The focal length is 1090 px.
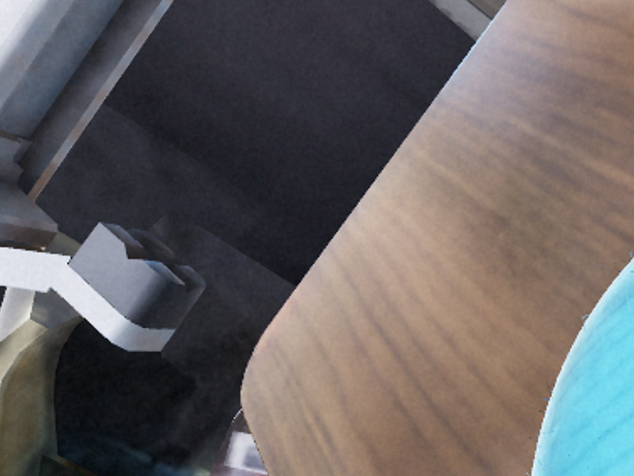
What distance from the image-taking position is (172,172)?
1604 millimetres

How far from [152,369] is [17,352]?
0.888ft

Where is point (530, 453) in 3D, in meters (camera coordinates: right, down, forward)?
(0.057, 0.057, 0.296)

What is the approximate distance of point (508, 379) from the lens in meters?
0.32

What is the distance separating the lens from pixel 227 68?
1.60m

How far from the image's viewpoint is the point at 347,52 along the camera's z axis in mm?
1632

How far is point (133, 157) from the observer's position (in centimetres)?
158.4

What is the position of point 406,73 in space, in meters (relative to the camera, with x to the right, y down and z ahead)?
(0.138, -0.256, 1.672)

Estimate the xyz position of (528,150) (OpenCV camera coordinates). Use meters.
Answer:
(0.073, -0.030, 0.375)

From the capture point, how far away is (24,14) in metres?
0.19

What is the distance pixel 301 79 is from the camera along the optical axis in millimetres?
1633

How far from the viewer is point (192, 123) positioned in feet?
5.28

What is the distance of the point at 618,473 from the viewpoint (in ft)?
0.43
